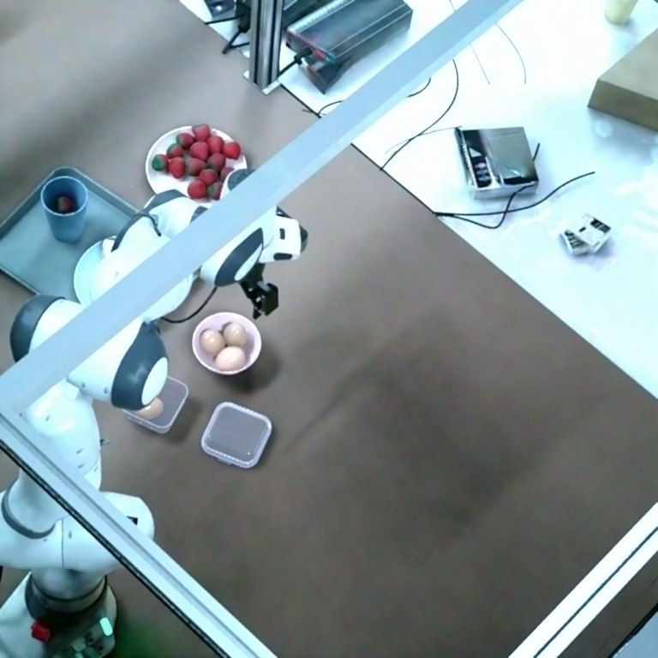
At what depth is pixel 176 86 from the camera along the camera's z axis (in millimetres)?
3449

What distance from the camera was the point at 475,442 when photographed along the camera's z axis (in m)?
3.146

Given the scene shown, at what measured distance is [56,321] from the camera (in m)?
2.392

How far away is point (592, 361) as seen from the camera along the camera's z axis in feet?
10.642

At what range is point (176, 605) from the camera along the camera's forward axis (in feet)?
5.543

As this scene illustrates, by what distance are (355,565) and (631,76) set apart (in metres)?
1.112

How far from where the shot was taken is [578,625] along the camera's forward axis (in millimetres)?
1713

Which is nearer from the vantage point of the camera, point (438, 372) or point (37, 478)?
point (37, 478)

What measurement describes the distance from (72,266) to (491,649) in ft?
3.281

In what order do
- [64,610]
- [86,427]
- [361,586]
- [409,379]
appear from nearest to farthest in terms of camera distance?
[86,427]
[64,610]
[361,586]
[409,379]

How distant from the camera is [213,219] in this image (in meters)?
1.893

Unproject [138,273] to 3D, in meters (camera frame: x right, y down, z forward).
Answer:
(-0.195, -0.057, 1.854)

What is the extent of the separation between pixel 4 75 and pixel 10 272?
0.443m

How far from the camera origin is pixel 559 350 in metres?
3.248

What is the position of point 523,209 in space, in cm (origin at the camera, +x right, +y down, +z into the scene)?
(36.2, -22.3, 337.8)

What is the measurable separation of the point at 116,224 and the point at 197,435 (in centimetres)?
44.4

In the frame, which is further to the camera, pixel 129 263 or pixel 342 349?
pixel 342 349
